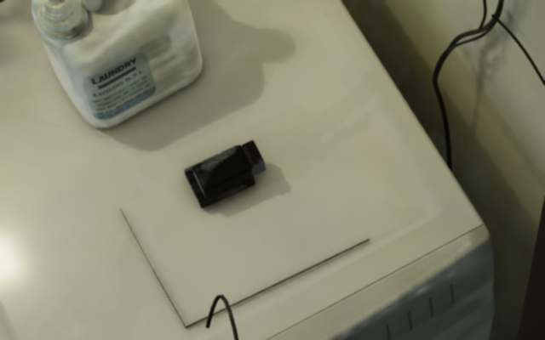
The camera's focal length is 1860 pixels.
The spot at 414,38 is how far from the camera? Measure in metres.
~2.84 meters
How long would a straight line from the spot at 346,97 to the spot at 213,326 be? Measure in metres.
~0.38 meters
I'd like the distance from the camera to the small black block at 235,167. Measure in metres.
~2.52 meters
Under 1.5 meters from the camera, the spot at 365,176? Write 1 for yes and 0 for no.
0
